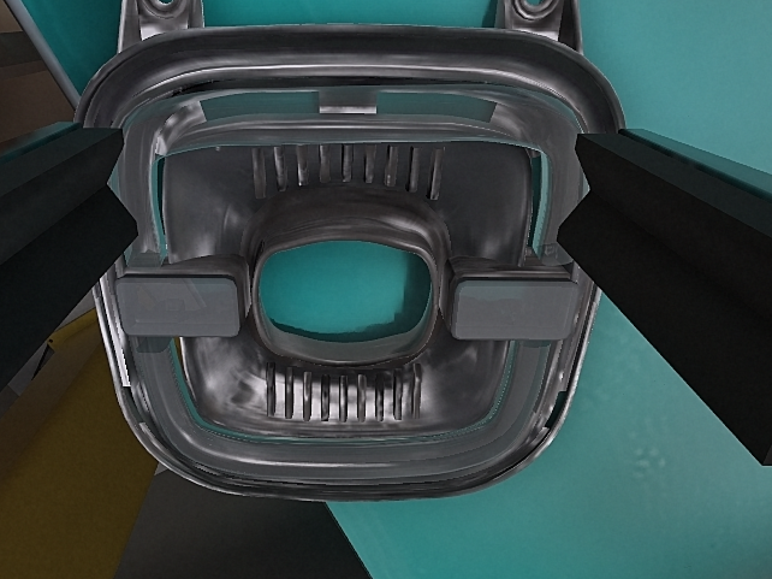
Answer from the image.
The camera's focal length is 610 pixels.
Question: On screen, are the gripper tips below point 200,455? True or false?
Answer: False.

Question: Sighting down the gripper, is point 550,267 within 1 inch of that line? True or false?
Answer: false

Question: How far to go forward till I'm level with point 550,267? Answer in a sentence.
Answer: The approach depth from the fingertips to point 550,267 is about 0.3 inches.

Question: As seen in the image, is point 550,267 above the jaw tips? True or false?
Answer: False.

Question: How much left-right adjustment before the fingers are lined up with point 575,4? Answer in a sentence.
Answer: Seen from the wrist camera, point 575,4 is offset from the fingertips by 1.8 inches right.

